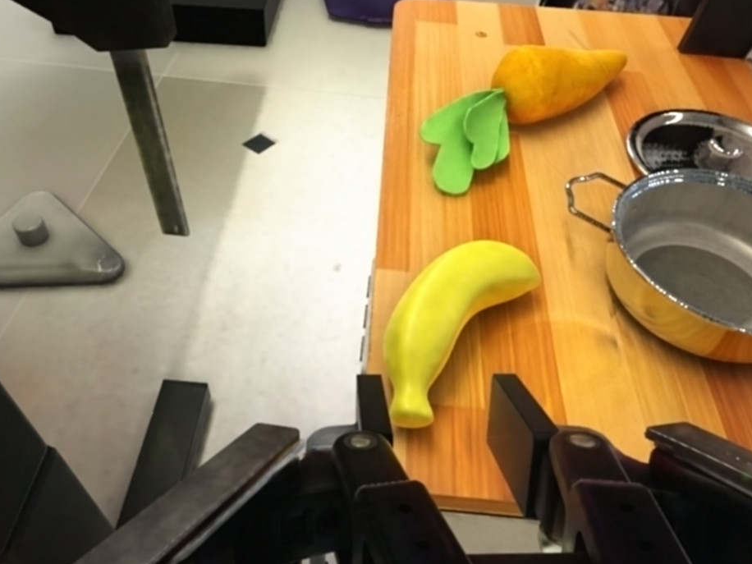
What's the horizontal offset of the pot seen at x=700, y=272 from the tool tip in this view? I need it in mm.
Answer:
142 mm right
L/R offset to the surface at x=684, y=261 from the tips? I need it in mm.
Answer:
137 mm right
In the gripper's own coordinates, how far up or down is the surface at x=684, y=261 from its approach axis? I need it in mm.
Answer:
16 mm up
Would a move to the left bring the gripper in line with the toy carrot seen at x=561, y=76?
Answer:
no
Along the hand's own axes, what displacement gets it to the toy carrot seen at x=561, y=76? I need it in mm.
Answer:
98 mm right, 104 mm up, 197 mm forward
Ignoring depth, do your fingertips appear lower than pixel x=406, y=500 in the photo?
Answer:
no
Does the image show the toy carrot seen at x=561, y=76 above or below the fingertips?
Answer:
above
